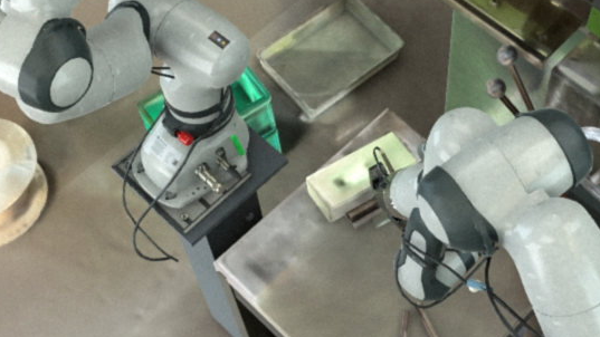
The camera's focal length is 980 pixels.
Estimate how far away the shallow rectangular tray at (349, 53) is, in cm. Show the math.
Actual span: about 36.1 cm
Edges: (281, 86), (378, 17)
Span in pixels = sqrt((378 - 281)^2 + (86 - 17)^2) = 119 px
Distance from the camera = focal length * actual span / span in pixels = 980 * 36.1 / 119 = 297.3 cm
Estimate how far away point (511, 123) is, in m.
1.177
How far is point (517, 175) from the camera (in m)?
1.119
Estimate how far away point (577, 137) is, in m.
1.139
